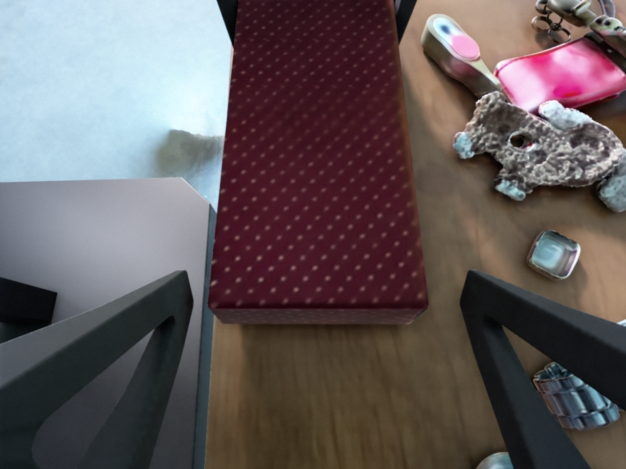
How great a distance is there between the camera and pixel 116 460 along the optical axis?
0.258 ft

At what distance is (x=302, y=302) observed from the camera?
0.337ft

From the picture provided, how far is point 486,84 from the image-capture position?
6.56 inches

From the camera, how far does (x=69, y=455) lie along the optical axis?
0.53m

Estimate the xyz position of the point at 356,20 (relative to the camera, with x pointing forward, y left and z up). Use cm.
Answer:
(14.3, -1.8, 8.9)

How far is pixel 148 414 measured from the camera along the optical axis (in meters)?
0.09

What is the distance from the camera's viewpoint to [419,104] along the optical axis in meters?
0.17

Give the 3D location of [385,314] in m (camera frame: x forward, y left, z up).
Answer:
(0.110, -0.023, -0.026)

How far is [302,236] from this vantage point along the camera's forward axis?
11.0 cm

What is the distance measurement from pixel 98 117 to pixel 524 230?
1217mm

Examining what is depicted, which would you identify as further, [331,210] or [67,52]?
[67,52]

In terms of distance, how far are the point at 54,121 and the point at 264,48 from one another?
3.976 ft

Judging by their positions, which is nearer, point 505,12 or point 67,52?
point 505,12

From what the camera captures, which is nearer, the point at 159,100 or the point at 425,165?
the point at 425,165

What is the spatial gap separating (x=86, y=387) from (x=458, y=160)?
2.177ft

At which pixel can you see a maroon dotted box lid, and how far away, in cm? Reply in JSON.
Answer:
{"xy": [283, 167], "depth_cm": 11.8}

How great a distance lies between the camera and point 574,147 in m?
0.16

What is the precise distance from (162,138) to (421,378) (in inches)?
42.25
